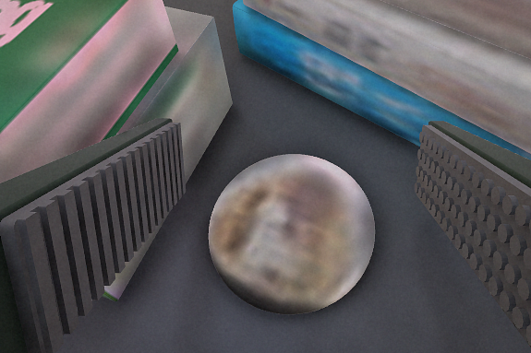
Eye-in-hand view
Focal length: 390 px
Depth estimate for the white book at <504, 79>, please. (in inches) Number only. 4.5
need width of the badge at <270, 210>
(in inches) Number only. 2.3
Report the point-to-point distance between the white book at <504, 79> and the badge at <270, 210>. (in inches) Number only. 3.4
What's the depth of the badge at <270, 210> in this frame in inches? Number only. 5.5
